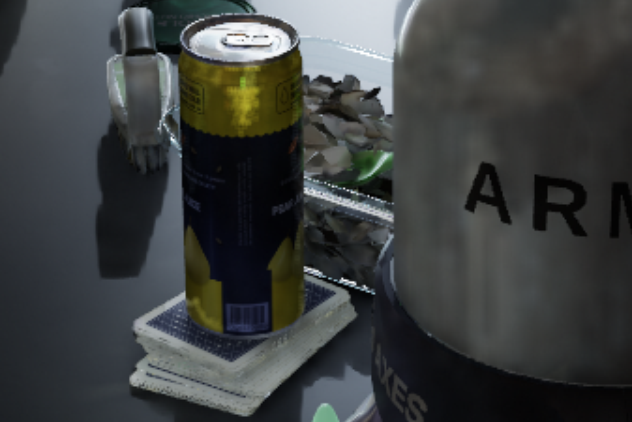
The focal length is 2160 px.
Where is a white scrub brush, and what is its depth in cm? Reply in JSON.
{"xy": [132, 90], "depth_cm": 117.7}
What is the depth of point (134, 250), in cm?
111.7
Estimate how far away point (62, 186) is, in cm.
118.5
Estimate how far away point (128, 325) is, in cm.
105.0
